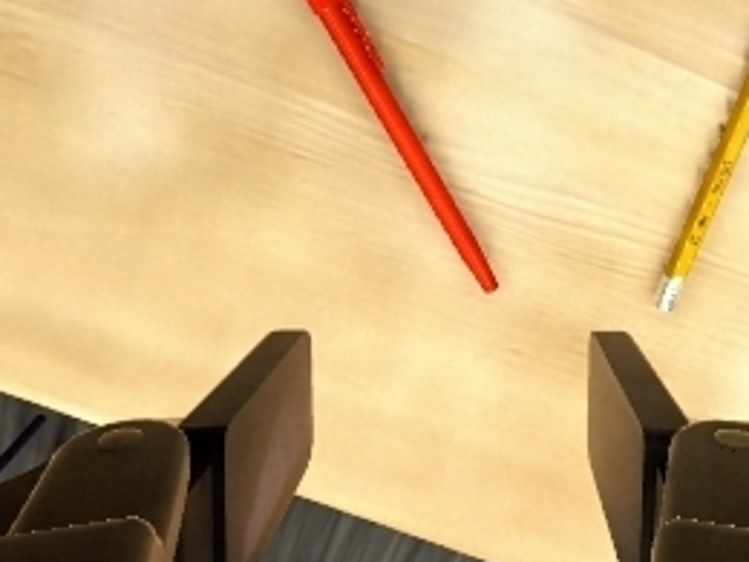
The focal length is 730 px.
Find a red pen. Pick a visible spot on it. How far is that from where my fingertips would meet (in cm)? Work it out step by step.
Where the fingertips would meet: at (446, 392), depth ≈ 11.7 cm
Red pen: at (355, 61), depth ≈ 22.8 cm
Ahead = object depth − fingertip depth = 22.8 − 11.7 = 11.1 cm
Right of the fingertips ≈ -3.4 cm
Down from the fingertips ≈ -7.1 cm
Straight-line distance = √(ahead² + right² + down²) = √(11.1² + (-3.4)² + (-7.1)²) = 13.6 cm
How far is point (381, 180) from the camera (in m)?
0.254
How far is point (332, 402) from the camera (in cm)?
29.6
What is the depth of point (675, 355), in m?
0.275
